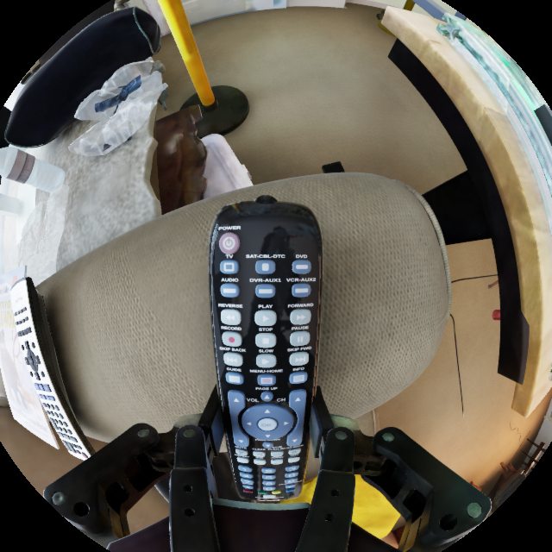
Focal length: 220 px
- distance from camera to the plastic water bottle at (49, 178): 23.1 centimeters.
- lens-to-spot at (351, 79) distance: 82.1 centimeters.
- the black remote control at (247, 247) to the plastic water bottle at (49, 178) straight line: 47.9 centimeters.
- distance from the clear bag at (97, 134) to the silver remote control at (37, 323): 32.6 centimeters.
- which farther the clear bag at (97, 134) or the spot at (123, 265): The clear bag at (97, 134).
- dist the spot at (356, 424) to the spot at (266, 188): 16.1 centimeters.
